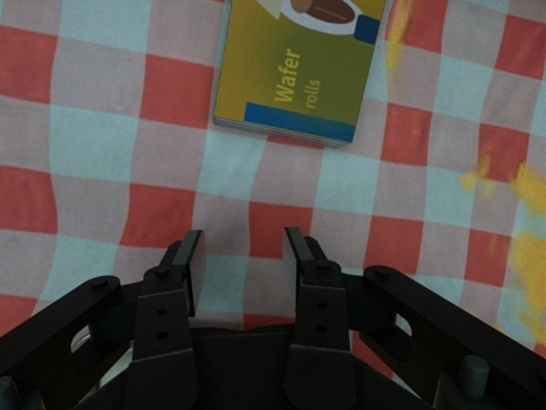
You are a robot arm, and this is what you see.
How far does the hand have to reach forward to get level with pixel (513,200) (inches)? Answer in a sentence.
Along the tool axis, pixel (513,200) sits beyond the tool tip by 4.1in.
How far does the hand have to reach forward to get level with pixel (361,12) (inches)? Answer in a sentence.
Along the tool axis, pixel (361,12) sits beyond the tool tip by 3.9in.
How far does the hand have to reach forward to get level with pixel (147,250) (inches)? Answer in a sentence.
Along the tool axis, pixel (147,250) sits beyond the tool tip by 2.7in.
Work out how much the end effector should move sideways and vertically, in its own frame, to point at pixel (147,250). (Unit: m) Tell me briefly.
The gripper should go 0.065m to the left and 0.031m down.
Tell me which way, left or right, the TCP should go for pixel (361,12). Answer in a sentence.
Compared with the jaws, pixel (361,12) is off to the right.
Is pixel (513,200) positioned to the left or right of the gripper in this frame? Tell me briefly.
Pixel (513,200) is positioned to the gripper's right.
